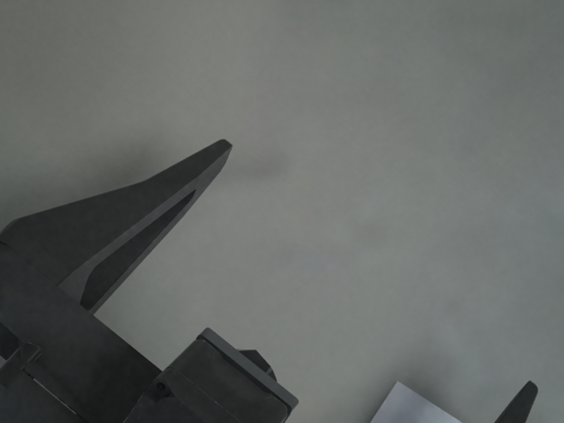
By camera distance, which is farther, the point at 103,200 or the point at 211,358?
the point at 103,200

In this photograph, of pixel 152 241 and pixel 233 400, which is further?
pixel 152 241

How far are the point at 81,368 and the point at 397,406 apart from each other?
165 mm

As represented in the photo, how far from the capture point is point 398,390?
656 mm

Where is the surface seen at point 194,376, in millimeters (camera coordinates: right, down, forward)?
(-18, 34, 441)

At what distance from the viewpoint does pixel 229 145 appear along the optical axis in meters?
0.574

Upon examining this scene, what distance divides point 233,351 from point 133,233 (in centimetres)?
10.3

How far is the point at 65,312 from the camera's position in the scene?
0.517 m

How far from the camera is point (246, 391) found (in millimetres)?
445

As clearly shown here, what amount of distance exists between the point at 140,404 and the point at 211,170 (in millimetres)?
143

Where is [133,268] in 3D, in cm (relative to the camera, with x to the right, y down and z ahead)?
(-4.0, 1.5, 58.0)

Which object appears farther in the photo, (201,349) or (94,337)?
(94,337)

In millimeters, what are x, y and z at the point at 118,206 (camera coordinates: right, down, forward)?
(-41, -1, 541)

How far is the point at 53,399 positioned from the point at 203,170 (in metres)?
0.085

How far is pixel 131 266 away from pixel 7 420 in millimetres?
71

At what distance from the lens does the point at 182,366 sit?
0.441 meters

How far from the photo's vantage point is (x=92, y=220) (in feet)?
1.753

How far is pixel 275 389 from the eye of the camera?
44.9 cm

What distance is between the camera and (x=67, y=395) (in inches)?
20.02

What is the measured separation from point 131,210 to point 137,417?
110 mm

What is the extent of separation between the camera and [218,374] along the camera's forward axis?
44.4cm

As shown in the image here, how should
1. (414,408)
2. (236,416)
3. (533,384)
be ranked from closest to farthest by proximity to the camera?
(236,416) → (533,384) → (414,408)

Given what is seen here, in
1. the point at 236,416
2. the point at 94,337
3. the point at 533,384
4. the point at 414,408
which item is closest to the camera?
the point at 236,416
